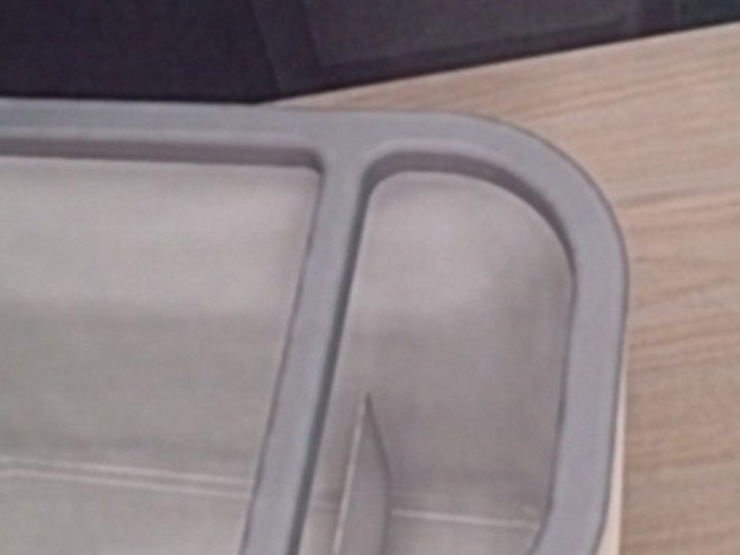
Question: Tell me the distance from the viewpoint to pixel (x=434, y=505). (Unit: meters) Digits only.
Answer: 0.27

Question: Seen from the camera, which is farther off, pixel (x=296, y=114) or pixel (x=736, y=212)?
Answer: pixel (x=736, y=212)

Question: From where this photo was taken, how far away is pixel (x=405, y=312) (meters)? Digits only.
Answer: 0.22

